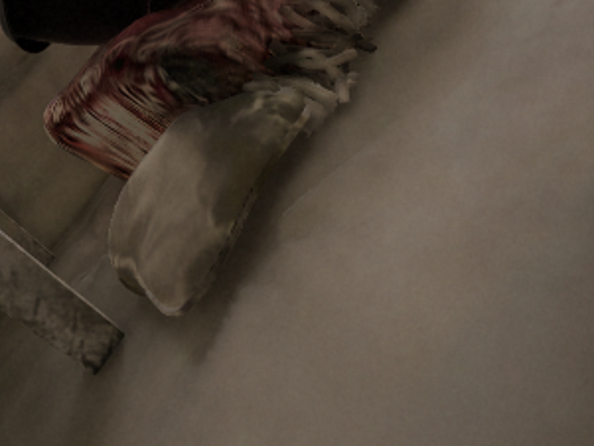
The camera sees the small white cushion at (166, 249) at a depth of 0.252 m.
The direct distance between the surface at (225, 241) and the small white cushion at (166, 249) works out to 0.030 m.
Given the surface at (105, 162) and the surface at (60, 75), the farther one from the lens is the surface at (60, 75).
